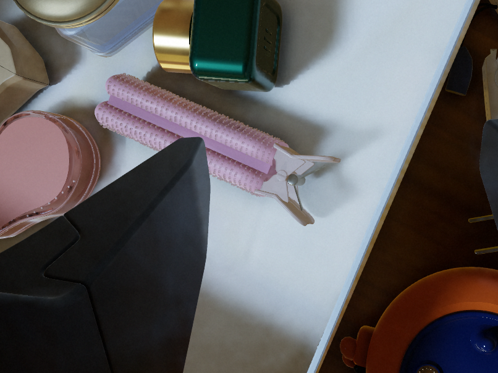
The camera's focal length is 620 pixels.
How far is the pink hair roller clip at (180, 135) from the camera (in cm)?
26.6
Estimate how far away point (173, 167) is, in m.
0.090
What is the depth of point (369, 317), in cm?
26.5
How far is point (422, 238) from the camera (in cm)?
26.2
